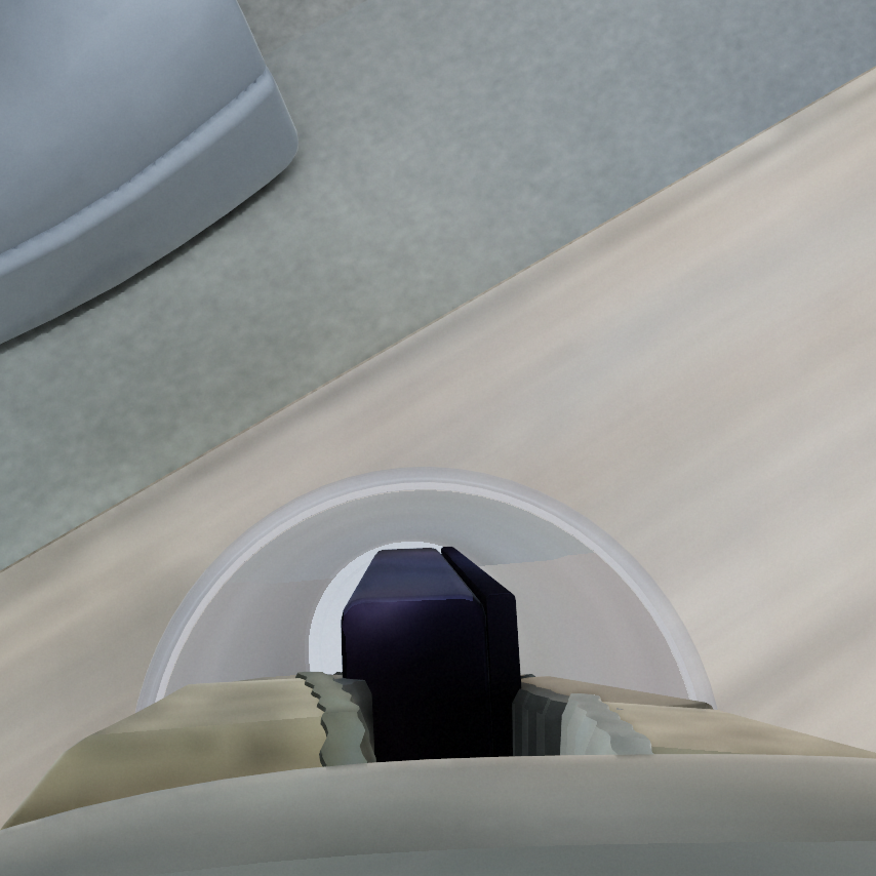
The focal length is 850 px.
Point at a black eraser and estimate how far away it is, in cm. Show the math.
Pixel: (432, 690)
Edges: (341, 657), (518, 649)
Span in the image = sqrt((518 - 341)^2 + (657 - 649)^2) = 177 px
Actual span ≈ 2.4 cm
Depth = focal length * actual span / span in the image = 850 * 2.4 / 177 = 11.5 cm
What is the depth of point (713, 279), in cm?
27.7
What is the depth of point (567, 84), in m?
0.775
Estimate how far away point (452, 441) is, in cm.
26.8
